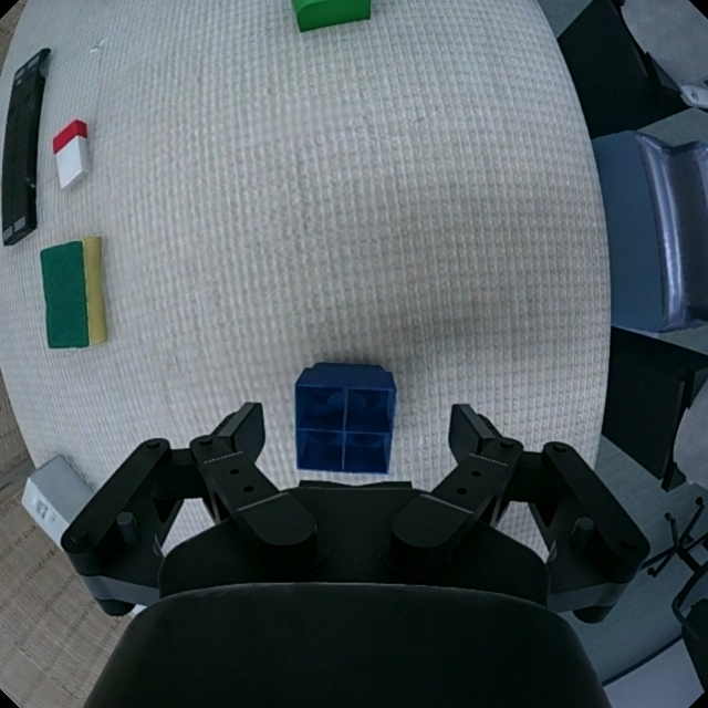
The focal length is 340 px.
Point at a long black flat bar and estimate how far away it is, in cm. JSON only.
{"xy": [22, 183], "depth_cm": 20.4}
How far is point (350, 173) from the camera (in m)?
0.227
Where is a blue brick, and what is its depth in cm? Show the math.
Pixel: (328, 433)
Edges: (341, 472), (346, 363)
Size in the image = √((346 - 341)² + (472 - 363)²) = 109 px
True size ≈ 8.0 cm
Depth = focal length × true size / size in the image = 340 × 8.0 / 109 = 25.0 cm
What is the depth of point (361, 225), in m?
0.237
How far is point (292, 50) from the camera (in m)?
0.198
